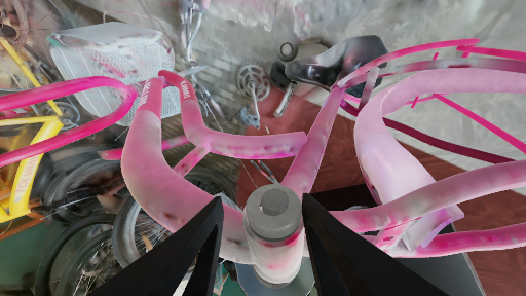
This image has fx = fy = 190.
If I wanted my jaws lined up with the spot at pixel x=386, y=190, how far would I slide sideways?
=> right: 10.2 cm
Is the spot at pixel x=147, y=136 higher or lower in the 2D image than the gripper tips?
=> higher
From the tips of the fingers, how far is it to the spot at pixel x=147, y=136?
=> about 19.8 cm
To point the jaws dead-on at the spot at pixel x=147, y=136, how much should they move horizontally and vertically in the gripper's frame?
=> left: 14.4 cm / down: 1.8 cm
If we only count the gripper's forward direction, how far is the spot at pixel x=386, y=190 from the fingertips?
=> about 3.5 cm
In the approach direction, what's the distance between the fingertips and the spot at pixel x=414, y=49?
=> about 32.2 cm
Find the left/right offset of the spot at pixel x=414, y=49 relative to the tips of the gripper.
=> right: 29.4 cm
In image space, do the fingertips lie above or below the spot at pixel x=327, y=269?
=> above
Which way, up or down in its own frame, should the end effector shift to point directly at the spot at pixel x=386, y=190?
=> down
